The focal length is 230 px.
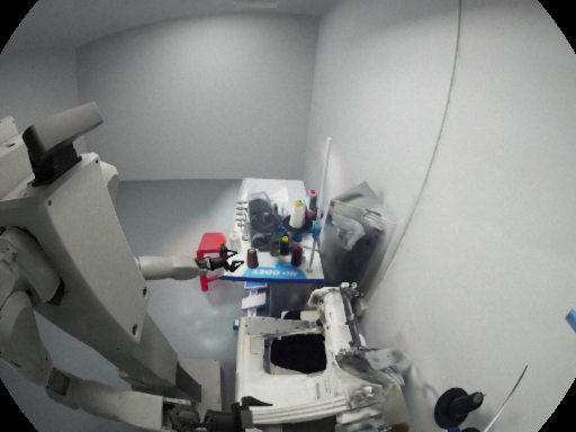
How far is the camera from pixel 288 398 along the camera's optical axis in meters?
0.61

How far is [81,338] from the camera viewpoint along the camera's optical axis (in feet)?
1.24

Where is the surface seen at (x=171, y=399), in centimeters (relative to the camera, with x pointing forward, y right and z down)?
(34.3, -26.0, 41.0)

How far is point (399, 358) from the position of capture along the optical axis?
0.46 m

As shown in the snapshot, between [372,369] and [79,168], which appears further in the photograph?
[372,369]

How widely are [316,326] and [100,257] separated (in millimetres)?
830

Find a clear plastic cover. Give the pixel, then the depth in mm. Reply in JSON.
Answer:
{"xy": [347, 232], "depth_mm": 1123}

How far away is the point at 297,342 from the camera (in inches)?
44.86

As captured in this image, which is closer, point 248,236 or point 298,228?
point 298,228

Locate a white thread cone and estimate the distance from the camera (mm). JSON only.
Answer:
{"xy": [298, 213], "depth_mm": 974}

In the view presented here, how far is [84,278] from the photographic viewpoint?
271 millimetres

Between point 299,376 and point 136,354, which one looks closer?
point 136,354

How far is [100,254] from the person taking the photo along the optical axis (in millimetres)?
330

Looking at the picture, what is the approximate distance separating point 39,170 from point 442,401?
3.395 feet

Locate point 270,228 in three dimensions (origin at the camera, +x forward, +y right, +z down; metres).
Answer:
(0.993, -0.076, 0.057)

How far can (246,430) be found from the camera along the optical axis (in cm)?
48.9

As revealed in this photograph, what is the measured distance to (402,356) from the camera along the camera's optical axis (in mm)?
464

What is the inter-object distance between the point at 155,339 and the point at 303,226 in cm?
76.8
